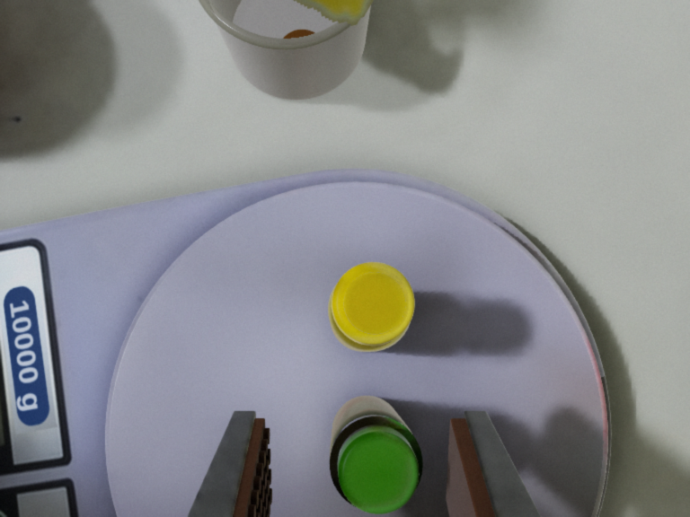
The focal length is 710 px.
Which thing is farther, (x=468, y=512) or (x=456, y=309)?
(x=456, y=309)

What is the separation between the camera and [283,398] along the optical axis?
0.202 m

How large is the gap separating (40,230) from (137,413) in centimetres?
6.9

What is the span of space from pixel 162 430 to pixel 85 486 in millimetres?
37

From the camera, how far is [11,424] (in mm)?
220

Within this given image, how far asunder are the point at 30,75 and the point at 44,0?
1.12 inches

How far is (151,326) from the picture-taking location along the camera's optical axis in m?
0.204

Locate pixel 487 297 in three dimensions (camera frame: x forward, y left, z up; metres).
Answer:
(0.206, -0.041, -0.011)

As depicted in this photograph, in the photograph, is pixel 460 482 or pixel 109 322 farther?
pixel 109 322

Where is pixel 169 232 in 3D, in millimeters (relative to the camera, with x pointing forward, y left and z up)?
(223, 55, 8)

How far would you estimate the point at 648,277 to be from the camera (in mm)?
247

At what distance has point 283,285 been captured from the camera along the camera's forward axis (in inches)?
8.10

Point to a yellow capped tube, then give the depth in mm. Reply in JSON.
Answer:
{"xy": [375, 299], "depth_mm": 137}

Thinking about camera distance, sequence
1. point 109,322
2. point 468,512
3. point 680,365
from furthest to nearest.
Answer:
point 680,365 → point 109,322 → point 468,512

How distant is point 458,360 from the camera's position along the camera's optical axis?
0.668ft

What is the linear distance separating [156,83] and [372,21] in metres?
0.081

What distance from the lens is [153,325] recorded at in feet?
0.670

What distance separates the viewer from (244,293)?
0.206 meters
